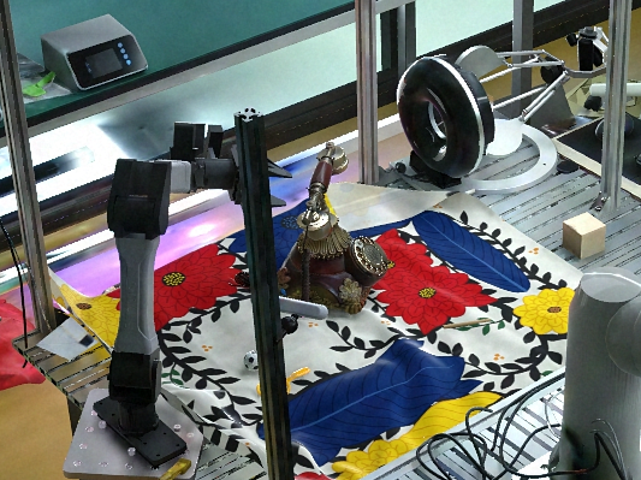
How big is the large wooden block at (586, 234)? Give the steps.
True size ≈ 9.6 cm
Edges: (561, 244), (606, 227)
Size in the image = √((606 − 561)² + (244 − 227)²) = 48 px
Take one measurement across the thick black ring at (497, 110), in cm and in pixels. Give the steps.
True size ≈ 29.1 cm
Edges: (491, 194), (502, 53)
Size in the image = √((502 − 491)² + (194 − 53)²) = 141 px
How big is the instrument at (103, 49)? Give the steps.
True size ≈ 21.9 cm
Edges: (47, 68), (135, 39)
Size in the image = √((135 − 47)² + (68 − 39)²) = 93 px
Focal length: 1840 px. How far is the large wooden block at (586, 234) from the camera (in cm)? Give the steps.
Depth = focal length × true size ÷ size in the image = 1840 × 9.6 ÷ 48 = 368.0 cm
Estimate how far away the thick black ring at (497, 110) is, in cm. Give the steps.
Depth = focal length × true size ÷ size in the image = 1840 × 29.1 ÷ 141 = 379.7 cm
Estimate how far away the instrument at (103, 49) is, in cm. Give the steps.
Depth = focal length × true size ÷ size in the image = 1840 × 21.9 ÷ 93 = 433.3 cm
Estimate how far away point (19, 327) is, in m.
4.703
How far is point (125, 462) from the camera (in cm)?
310.7
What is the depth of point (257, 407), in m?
3.232
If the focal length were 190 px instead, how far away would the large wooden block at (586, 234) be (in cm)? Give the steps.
Depth = focal length × true size ÷ size in the image = 190 × 9.6 ÷ 48 = 38.0 cm
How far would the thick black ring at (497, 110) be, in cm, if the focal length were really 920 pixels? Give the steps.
Depth = focal length × true size ÷ size in the image = 920 × 29.1 ÷ 141 = 189.9 cm
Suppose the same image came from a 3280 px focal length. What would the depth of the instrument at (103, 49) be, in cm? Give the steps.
Depth = focal length × true size ÷ size in the image = 3280 × 21.9 ÷ 93 = 772.4 cm
